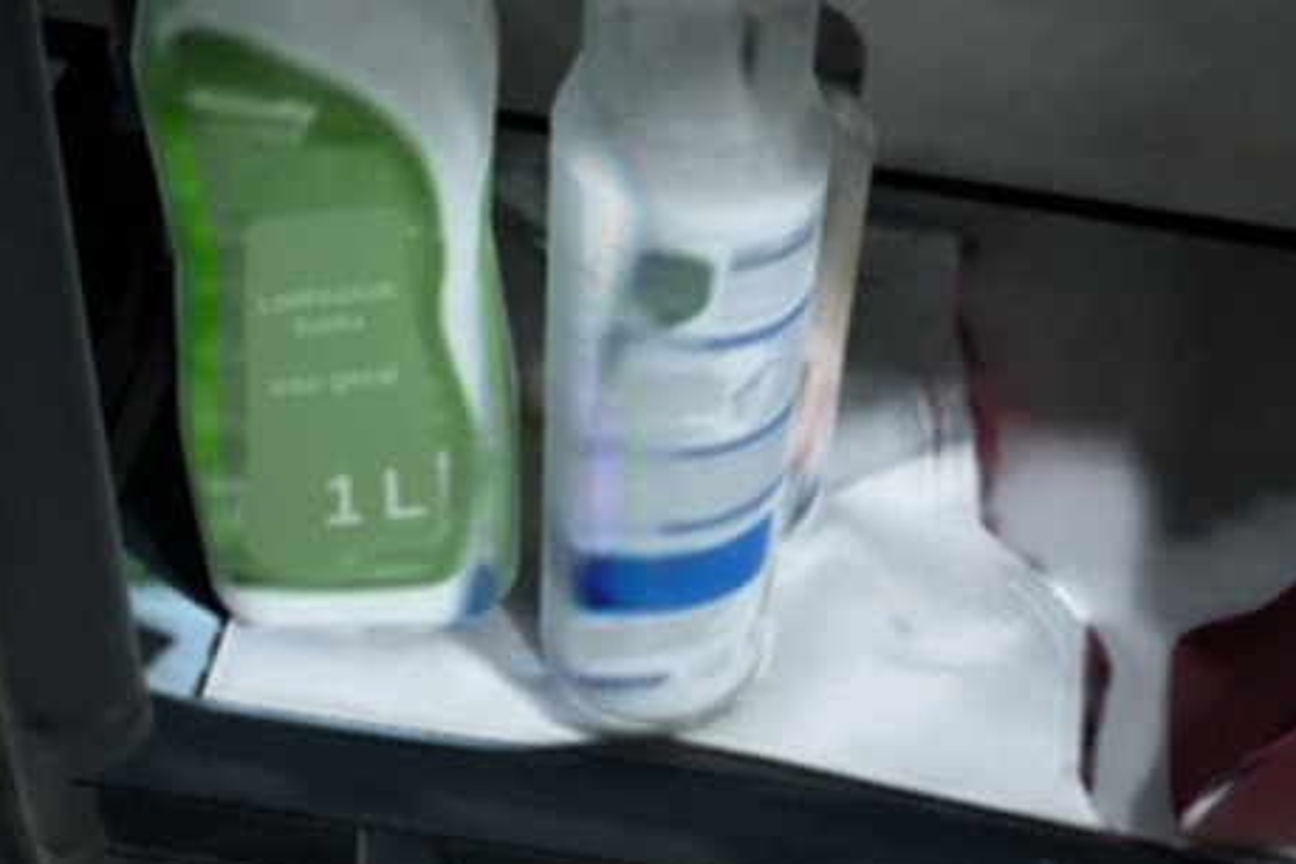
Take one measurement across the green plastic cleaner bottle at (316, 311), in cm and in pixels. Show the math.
Physical span ≈ 7.4 cm
Endpoints: (178, 319), (504, 301)
Span in pixels = sqrt((504 - 178)^2 + (319 - 301)^2) = 326 px
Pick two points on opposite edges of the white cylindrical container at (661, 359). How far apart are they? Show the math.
Physical span ≈ 5.9 cm
Endpoints: (545, 357), (804, 362)
Span in pixels = sqrt((804 - 545)^2 + (362 - 357)^2) = 259 px
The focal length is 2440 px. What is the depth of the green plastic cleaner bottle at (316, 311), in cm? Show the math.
Depth = focal length * physical span / span in pixels = 2440 * 7.4 / 326 = 55.4 cm
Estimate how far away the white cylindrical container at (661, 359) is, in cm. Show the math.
Depth = focal length * physical span / span in pixels = 2440 * 5.9 / 259 = 55.6 cm
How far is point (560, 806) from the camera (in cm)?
62.2
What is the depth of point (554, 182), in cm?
52.2
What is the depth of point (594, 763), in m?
0.635
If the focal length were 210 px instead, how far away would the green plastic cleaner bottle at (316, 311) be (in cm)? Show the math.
Depth = focal length * physical span / span in pixels = 210 * 7.4 / 326 = 4.8 cm
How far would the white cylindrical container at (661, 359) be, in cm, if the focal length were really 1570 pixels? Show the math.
Depth = focal length * physical span / span in pixels = 1570 * 5.9 / 259 = 35.8 cm
